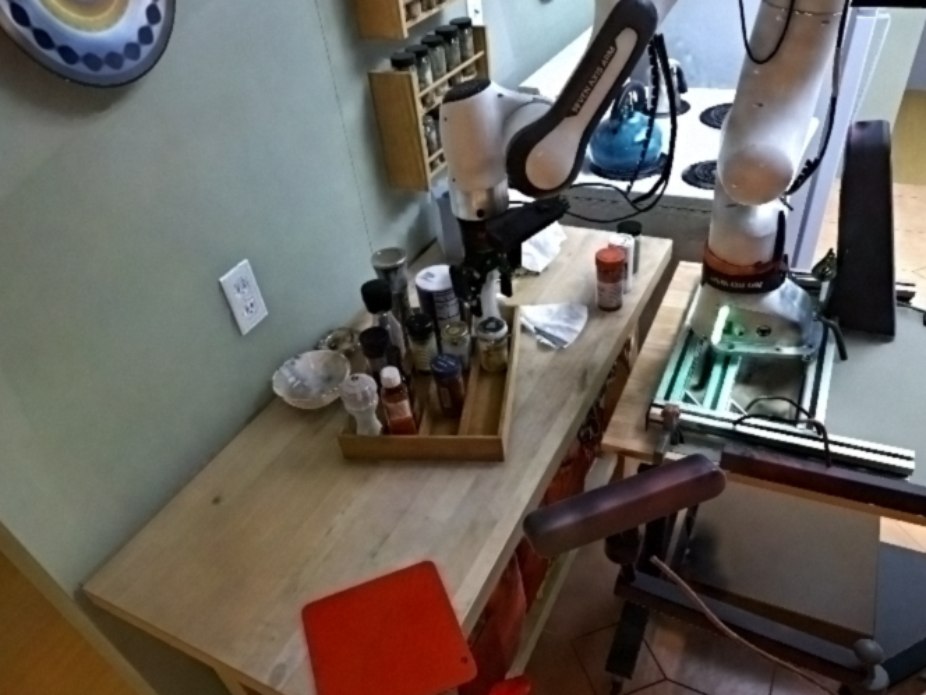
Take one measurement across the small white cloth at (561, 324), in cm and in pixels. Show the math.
Physical size ≈ 11.5 cm
Edge pixels: (525, 327), (585, 323)
Size in pixels = √((585 − 525)² + (327 − 323)²) = 60 px
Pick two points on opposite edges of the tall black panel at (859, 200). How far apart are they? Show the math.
Physical size ≈ 37.2 cm
Edge pixels: (859, 121), (859, 331)
Size in pixels = 331 − 121 = 210 px
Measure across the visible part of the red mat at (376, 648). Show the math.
Physical size ≈ 18.6 cm
Edge pixels: (313, 674), (455, 617)
Size in pixels = √((455 − 313)² + (674 − 617)²) = 153 px
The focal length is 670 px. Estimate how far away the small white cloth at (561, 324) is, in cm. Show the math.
Distance from the camera = focal length × physical size ÷ size in pixels = 670 × 11.5 ÷ 60 = 128.4 cm
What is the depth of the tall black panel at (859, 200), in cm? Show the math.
Distance from the camera = focal length × physical size ÷ size in pixels = 670 × 37.2 ÷ 210 = 118.7 cm
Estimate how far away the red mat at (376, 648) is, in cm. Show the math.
Distance from the camera = focal length × physical size ÷ size in pixels = 670 × 18.6 ÷ 153 = 81.5 cm
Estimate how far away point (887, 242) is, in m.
1.129
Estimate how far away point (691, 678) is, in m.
1.675
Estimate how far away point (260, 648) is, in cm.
85.6
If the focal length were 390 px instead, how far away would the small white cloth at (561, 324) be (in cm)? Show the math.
Distance from the camera = focal length × physical size ÷ size in pixels = 390 × 11.5 ÷ 60 = 74.8 cm
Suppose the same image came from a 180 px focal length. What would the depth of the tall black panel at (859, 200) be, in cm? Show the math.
Distance from the camera = focal length × physical size ÷ size in pixels = 180 × 37.2 ÷ 210 = 31.9 cm
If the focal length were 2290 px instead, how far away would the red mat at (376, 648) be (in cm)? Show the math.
Distance from the camera = focal length × physical size ÷ size in pixels = 2290 × 18.6 ÷ 153 = 278.4 cm
